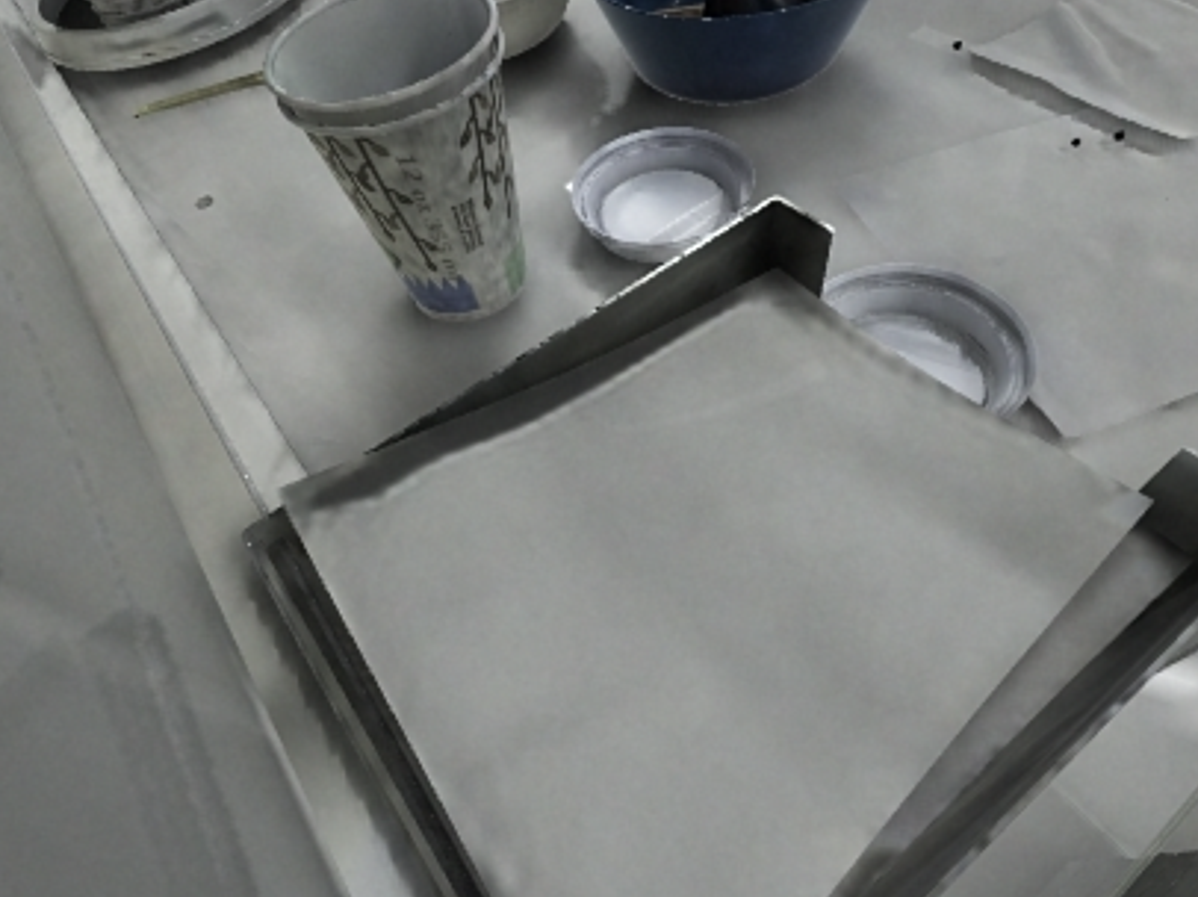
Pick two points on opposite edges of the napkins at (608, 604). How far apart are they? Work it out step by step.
Physical size: about 13.1 cm
Edge pixels: (402, 439), (884, 825)
Size in pixels = sqrt((884 - 402)^2 + (825 - 439)^2) = 618 px
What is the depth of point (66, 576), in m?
0.110
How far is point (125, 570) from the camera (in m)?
0.131
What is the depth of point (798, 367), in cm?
19.8
